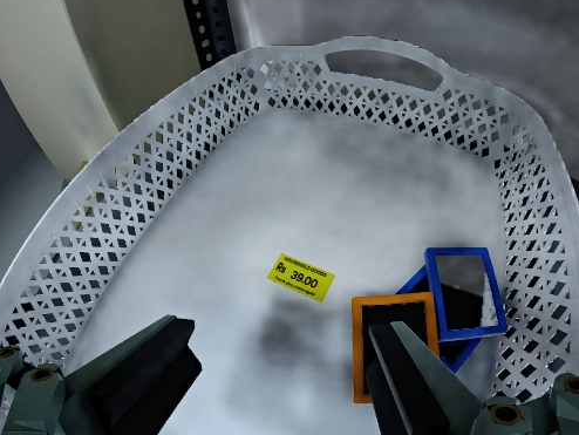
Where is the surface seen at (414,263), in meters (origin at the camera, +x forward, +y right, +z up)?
(0.148, 0.072, -0.026)

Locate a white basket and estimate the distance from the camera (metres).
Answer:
[266,303], 0.146 metres

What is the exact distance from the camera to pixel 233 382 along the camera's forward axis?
0.394 ft

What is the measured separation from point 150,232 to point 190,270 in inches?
2.03

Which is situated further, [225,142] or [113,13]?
[113,13]

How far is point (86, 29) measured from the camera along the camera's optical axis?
38.4 cm

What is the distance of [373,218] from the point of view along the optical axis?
6.77 inches

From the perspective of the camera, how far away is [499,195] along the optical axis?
167 millimetres

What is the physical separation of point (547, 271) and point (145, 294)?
228 millimetres

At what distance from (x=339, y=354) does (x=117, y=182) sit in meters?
0.171

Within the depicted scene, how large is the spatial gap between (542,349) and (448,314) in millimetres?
52

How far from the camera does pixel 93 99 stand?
1.013 m

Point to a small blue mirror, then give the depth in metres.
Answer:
(470, 300), 0.118 metres

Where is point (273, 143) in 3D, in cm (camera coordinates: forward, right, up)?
(23.3, -1.4, 6.3)

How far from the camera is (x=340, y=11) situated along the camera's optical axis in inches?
8.82

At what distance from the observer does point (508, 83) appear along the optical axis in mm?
188

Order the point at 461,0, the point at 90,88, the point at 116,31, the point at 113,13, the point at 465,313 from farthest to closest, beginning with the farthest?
the point at 90,88 > the point at 116,31 > the point at 113,13 > the point at 461,0 > the point at 465,313

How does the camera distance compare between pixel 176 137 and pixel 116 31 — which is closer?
pixel 176 137

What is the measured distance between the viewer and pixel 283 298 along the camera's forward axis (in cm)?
14.6
